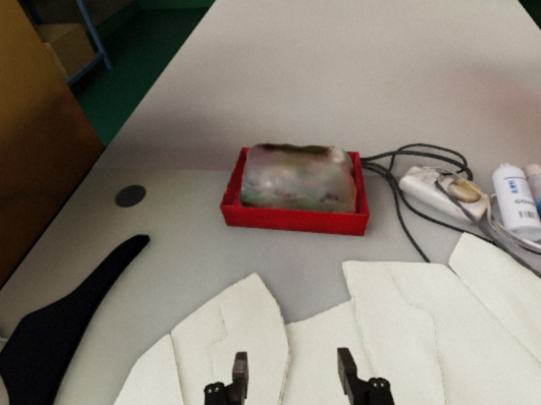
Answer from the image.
(1) I'm trying to tell which is farther from the camera, the white bottle at (515,215) or the black clothes hanger at (31,368).
Solution: the white bottle
(2) How much further from the camera does the white power strip at (408,182) appear to be than point (509,259)? No need to be exact.
Solution: 7 cm
(3) Distance from camera to point (514,263) minus distance to point (453,330): what is it? No need to be exact.
Solution: 5 cm
(4) Tell me the distance from the viewpoint to the plastic bag at (264,183). No need to be exact.
Solution: 40 cm
